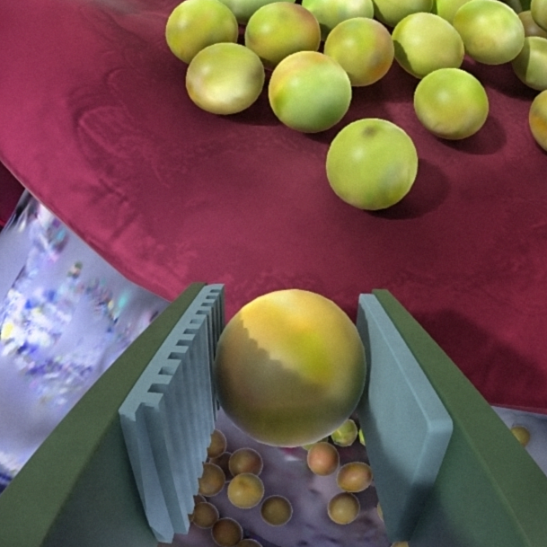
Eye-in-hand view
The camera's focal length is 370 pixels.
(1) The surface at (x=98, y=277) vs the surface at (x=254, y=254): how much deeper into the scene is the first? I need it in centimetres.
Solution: around 10.8 cm
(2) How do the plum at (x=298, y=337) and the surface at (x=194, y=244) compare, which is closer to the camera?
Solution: the plum at (x=298, y=337)
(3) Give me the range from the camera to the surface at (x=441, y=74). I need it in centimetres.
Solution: around 12.6 cm
